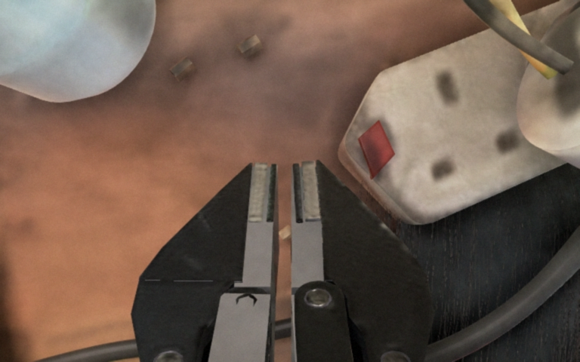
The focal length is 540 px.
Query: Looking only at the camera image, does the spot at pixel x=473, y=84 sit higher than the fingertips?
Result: yes
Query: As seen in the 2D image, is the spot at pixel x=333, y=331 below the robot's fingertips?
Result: yes
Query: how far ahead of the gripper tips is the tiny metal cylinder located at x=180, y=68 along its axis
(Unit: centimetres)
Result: 7.7
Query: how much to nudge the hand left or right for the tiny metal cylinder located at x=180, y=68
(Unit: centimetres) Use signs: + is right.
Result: -3.6
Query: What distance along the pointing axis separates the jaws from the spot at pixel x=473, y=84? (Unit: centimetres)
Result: 5.6
